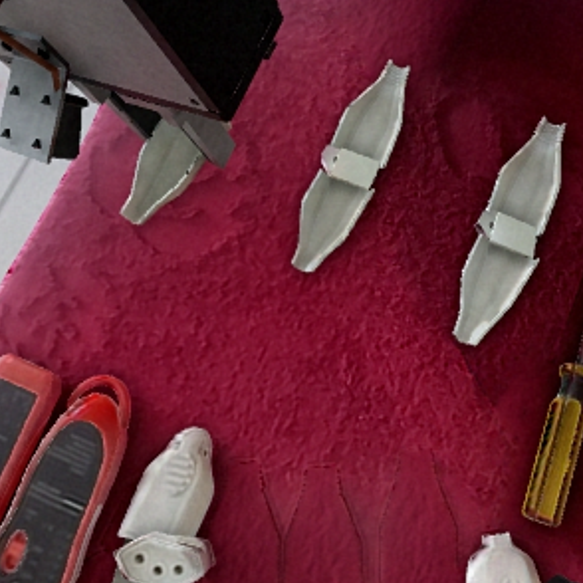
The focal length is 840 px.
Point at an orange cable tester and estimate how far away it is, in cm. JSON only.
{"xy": [16, 576], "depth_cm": 38.8}
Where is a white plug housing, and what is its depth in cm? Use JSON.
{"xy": [181, 157], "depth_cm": 39.5}
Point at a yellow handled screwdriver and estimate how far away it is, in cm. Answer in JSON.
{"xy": [552, 453], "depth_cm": 39.3}
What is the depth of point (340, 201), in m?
0.449
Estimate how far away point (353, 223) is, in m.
0.435
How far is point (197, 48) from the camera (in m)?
0.249
